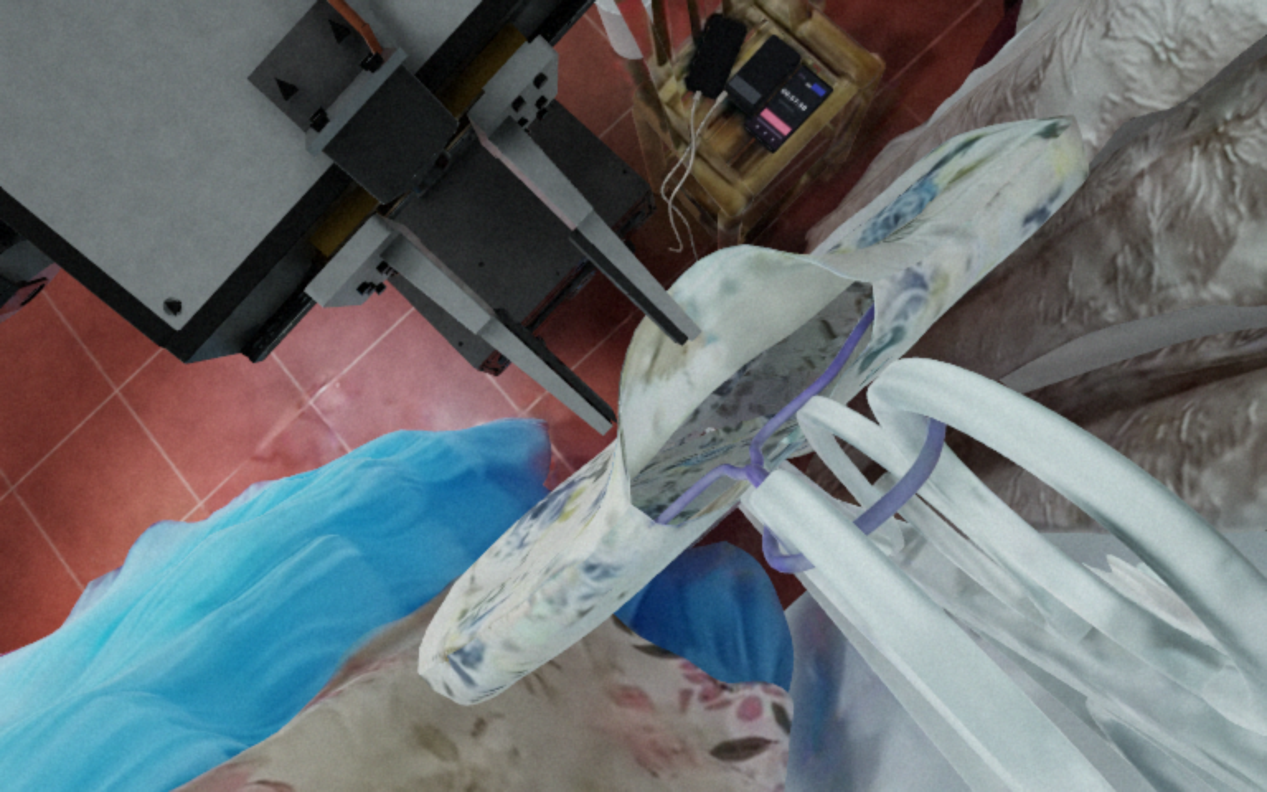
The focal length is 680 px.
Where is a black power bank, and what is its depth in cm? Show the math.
Location: (764, 66)
Edge pixels: (735, 104), (789, 46)
Size in pixels = √((789 - 735)² + (104 - 46)²) = 79 px
Actual size ≈ 13.9 cm
Distance = focal length · actual size / size in pixels = 680 · 13.9 / 79 = 119.6 cm
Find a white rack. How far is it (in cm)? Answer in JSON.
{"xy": [1124, 683], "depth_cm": 17.2}
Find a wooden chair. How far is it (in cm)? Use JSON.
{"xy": [863, 71], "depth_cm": 124.5}
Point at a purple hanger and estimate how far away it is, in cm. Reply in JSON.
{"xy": [751, 472], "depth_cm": 22.2}
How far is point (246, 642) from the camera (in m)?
0.424
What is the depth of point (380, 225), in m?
0.170
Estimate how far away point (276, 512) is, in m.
0.540
